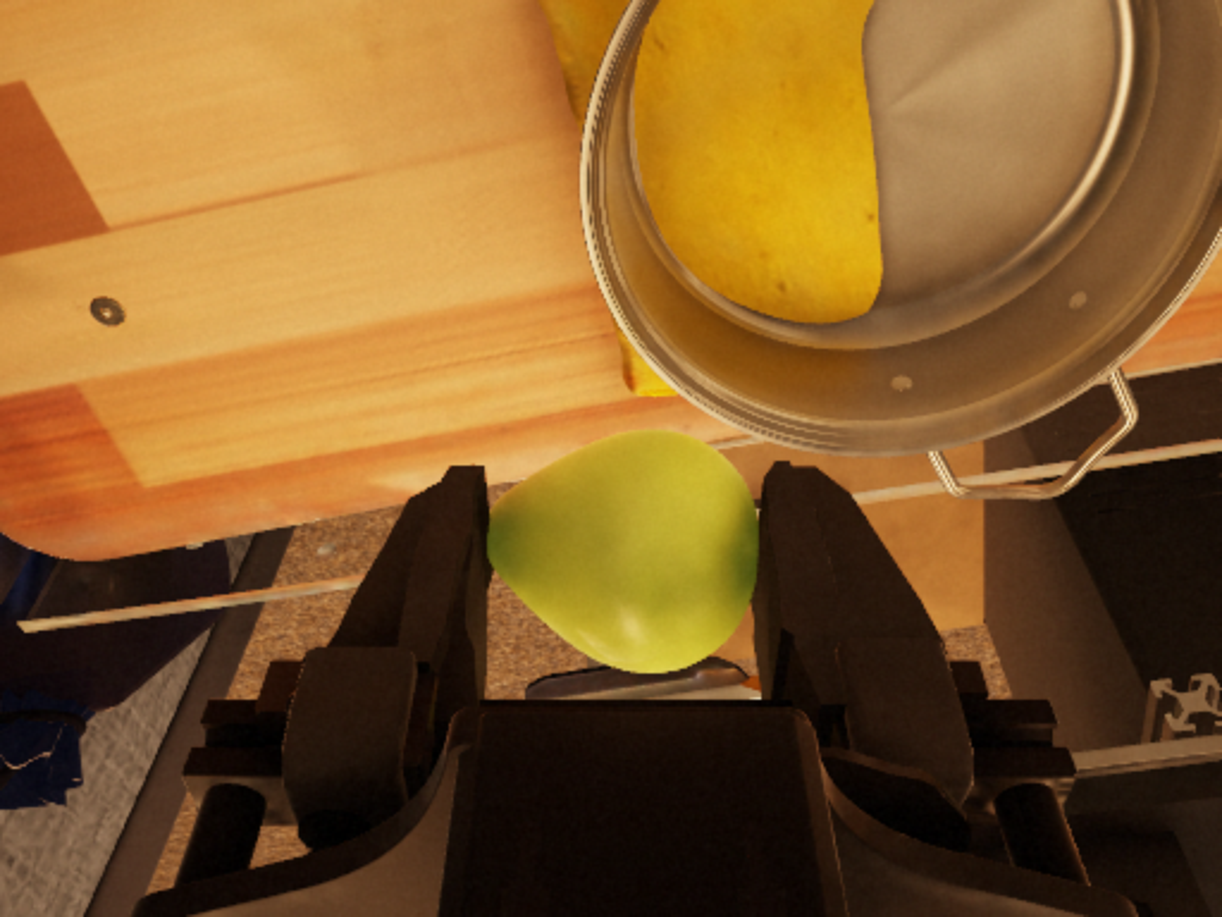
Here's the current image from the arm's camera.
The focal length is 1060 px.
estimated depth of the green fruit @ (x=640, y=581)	13.6 centimetres.
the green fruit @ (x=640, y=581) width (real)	3.4 centimetres.
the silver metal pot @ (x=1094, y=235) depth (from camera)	18.7 centimetres.
